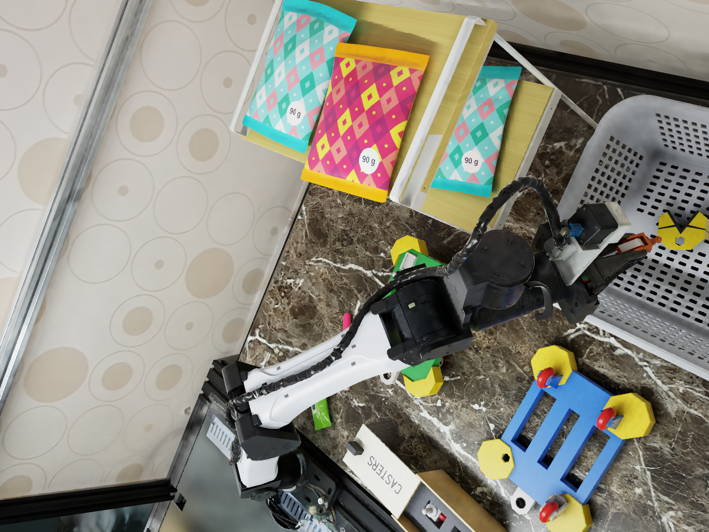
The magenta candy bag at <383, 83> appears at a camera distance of 68 cm.
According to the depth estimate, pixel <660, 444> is 78 cm from the camera.
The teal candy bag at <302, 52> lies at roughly 75 cm from the camera.
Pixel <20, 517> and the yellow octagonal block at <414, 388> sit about 73 cm from each other.
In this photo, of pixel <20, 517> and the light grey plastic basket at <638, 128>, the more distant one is pixel <20, 517>.
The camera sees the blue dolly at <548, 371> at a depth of 82 cm.
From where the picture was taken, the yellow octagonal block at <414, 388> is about 94 cm away.
